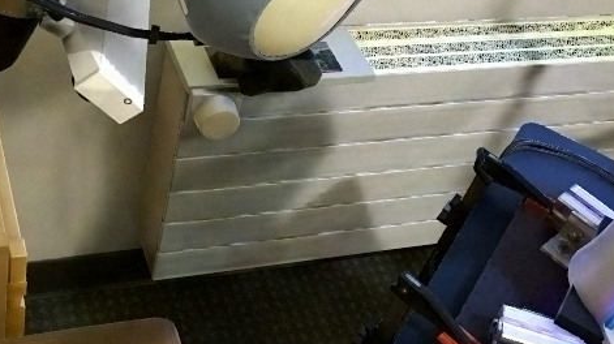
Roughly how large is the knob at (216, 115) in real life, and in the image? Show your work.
Real size ≈ 6.7 cm
Edges: (207, 97), (227, 137)
Size in the image = √((227 - 207)² + (137 - 97)²) = 45 px
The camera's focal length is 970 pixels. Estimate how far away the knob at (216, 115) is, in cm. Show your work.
Distance = focal length × real size / size in the image = 970 × 6.7 / 45 = 144.4 cm
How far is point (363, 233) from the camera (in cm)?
178.1
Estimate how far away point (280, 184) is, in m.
1.608
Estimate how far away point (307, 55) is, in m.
1.433
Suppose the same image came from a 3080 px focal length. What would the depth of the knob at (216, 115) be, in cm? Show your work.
Distance = focal length × real size / size in the image = 3080 × 6.7 / 45 = 458.6 cm
